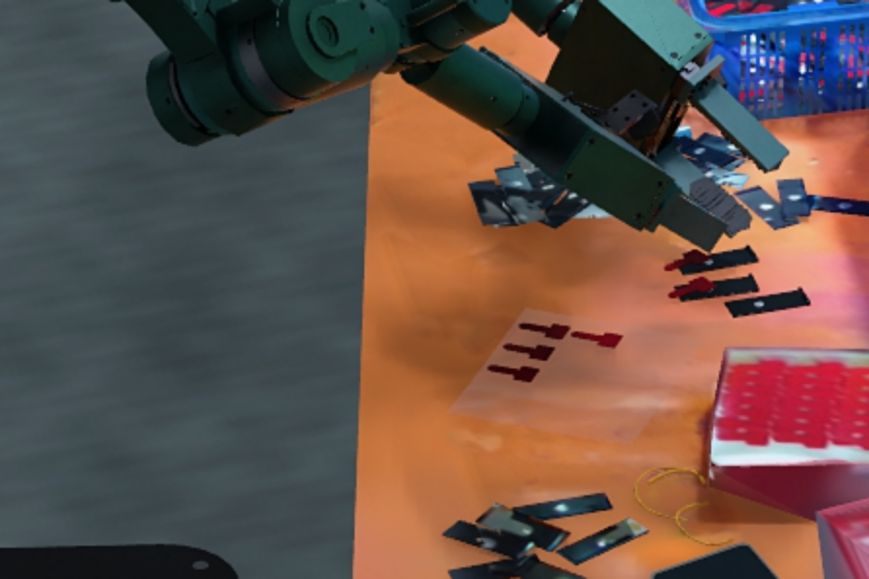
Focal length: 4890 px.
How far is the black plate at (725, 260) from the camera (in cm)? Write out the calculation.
Real size ≈ 5.7 cm
Opposite edges: (680, 268), (755, 253)
Size in the image = √((755 - 680)² + (268 - 253)²) = 76 px
Depth = focal length · real size / size in the image = 4890 · 5.7 / 76 = 366.8 cm
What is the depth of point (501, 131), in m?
3.34
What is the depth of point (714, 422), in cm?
328.0
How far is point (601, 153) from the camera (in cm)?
329.9
